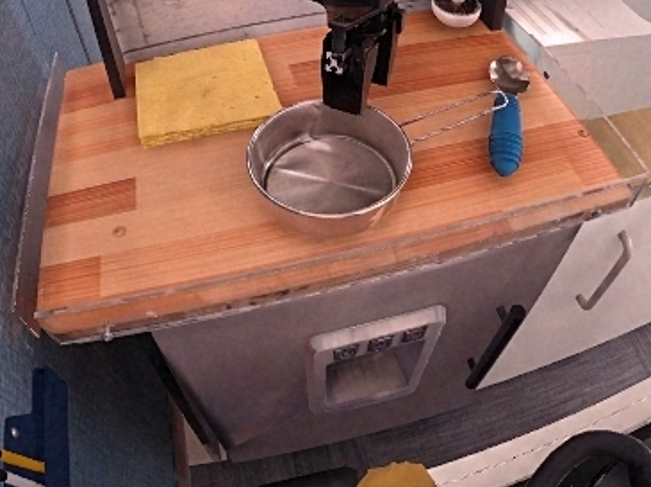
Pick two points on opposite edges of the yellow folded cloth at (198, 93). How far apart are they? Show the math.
Physical size ~ 10.5 cm
Edge pixels: (137, 106), (271, 79)
Apparent size = sqrt((271 - 137)**2 + (106 - 79)**2) = 137 px
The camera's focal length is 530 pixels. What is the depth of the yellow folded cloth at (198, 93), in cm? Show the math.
Depth = focal length * physical size / apparent size = 530 * 10.5 / 137 = 40.6 cm
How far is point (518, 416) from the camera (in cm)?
69.4
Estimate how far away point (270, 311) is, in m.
0.36
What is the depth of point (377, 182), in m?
0.34
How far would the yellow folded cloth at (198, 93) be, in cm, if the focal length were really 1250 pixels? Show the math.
Depth = focal length * physical size / apparent size = 1250 * 10.5 / 137 = 95.8 cm
